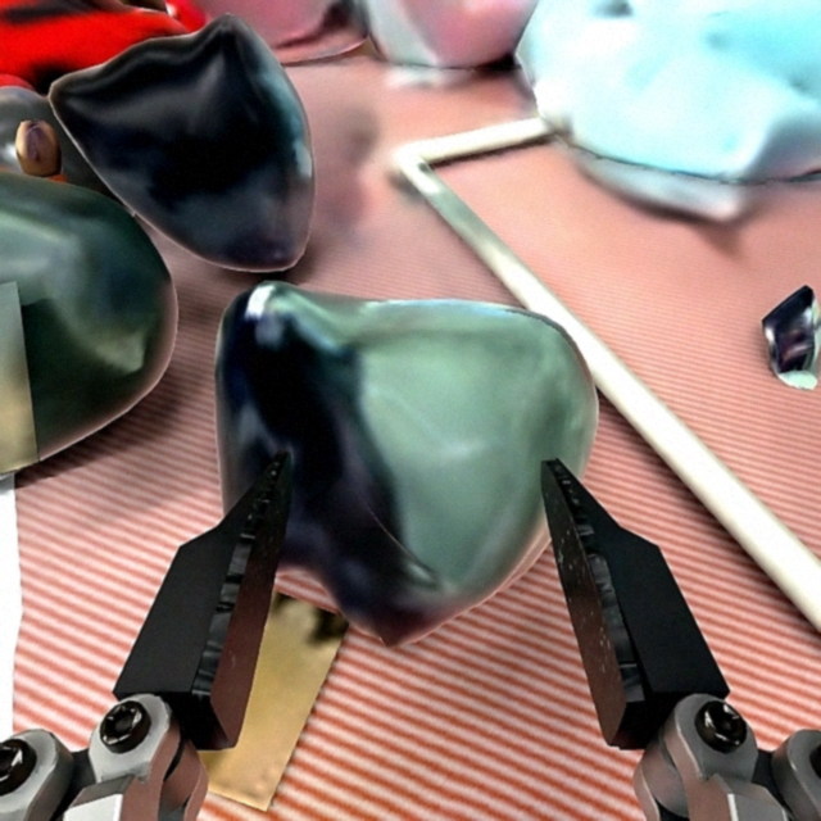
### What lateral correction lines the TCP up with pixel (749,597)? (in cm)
15.9 centimetres to the right

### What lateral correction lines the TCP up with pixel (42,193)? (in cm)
17.4 centimetres to the left

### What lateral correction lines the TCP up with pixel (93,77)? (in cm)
18.5 centimetres to the left

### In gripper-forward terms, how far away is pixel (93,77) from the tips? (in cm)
approx. 25.1 centimetres

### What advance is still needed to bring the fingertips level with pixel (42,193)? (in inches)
approx. 6.1 inches

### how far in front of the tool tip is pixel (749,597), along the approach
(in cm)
approx. 4.4 centimetres

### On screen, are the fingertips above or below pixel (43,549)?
above

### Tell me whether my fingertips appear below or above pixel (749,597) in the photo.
above

